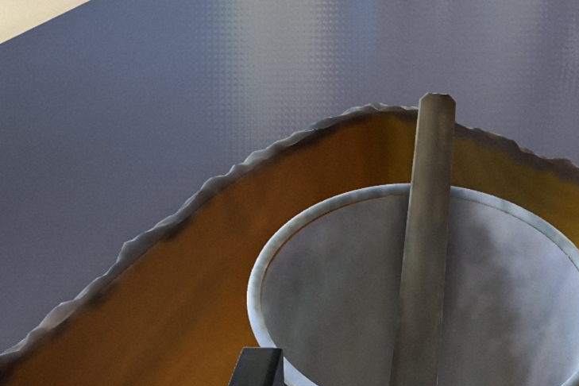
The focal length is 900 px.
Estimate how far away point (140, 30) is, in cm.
57.6
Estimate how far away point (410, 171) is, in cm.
41.5
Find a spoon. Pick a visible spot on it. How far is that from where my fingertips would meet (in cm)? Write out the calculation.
Where the fingertips would meet: at (511, 372), depth ≈ 17.3 cm
Spoon: at (419, 370), depth ≈ 25.9 cm
Forward = object depth - fingertip depth = 25.9 - 17.3 = 8.6 cm
Right of the fingertips ≈ -1.6 cm
Down from the fingertips ≈ 1.1 cm
Straight-line distance = sqrt(forward^2 + right^2 + down^2) = sqrt(8.6^2 + (-1.6)^2 + 1.1^2) = 8.8 cm
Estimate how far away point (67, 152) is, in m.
0.471
